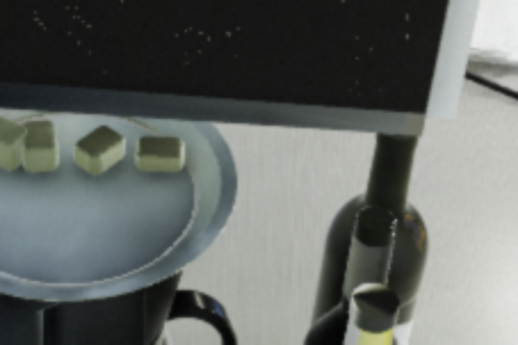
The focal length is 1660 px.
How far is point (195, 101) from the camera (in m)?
0.886
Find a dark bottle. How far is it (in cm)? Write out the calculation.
Location: (375, 323)
Edge pixels: (349, 312), (396, 319)
Size in the image = √((396 - 349)² + (319 - 312)²) = 48 px
True size ≈ 3.1 cm
Depth = focal length × true size / size in the image = 1660 × 3.1 / 48 = 107.2 cm
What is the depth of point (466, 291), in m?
1.516
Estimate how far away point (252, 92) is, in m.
0.882
